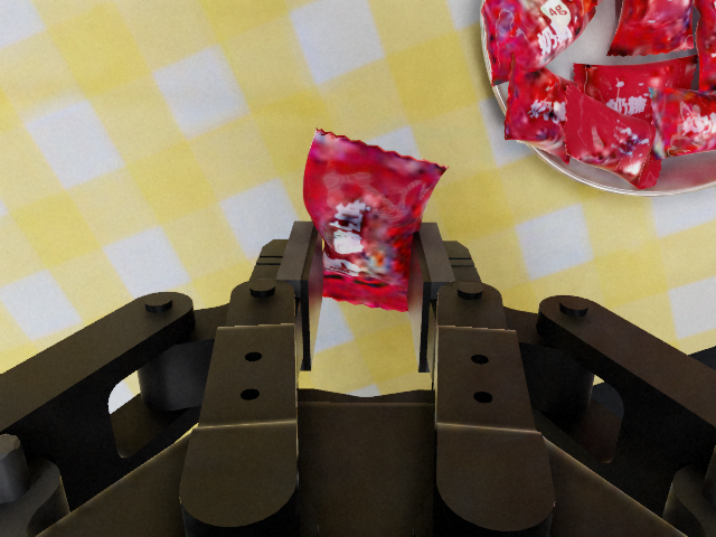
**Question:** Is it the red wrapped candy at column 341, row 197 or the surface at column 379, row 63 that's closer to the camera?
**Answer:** the red wrapped candy at column 341, row 197

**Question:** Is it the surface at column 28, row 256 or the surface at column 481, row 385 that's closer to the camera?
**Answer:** the surface at column 481, row 385

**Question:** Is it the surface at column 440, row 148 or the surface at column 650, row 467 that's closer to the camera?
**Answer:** the surface at column 650, row 467

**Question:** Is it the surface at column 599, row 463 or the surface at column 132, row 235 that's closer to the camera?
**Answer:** the surface at column 599, row 463

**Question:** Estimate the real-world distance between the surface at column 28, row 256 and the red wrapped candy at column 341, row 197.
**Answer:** about 180 mm

